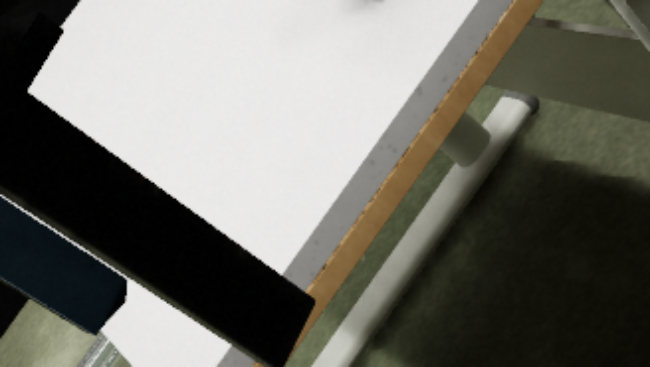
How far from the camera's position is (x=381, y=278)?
5.459ft

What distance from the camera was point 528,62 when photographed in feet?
4.05

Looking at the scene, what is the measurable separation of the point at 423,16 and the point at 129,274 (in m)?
0.56

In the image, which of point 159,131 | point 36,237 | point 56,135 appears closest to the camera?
point 56,135

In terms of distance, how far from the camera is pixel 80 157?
247 mm

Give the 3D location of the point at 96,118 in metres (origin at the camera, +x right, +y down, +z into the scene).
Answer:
(-0.222, -0.063, 1.148)

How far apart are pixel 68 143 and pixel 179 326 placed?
0.55m

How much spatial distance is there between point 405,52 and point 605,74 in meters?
0.40

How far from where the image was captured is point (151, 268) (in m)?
0.26

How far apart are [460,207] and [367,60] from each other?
87.2 centimetres

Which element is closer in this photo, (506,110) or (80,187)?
(80,187)

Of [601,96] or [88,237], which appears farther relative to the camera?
[601,96]

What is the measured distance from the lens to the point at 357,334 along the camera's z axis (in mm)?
1632

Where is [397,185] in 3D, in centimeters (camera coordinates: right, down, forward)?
(4.5, 0.1, 74.8)

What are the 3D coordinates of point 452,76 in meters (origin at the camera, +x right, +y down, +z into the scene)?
(0.080, -0.067, 0.750)

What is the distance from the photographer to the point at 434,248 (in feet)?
5.43

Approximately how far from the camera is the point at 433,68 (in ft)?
2.44

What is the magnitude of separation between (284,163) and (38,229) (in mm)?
461

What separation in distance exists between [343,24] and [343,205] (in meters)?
0.18

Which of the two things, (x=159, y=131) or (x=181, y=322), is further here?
(x=159, y=131)

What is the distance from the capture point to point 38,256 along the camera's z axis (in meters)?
0.35

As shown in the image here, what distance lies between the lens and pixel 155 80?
1088 mm

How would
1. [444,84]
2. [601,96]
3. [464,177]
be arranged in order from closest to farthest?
[444,84] < [601,96] < [464,177]
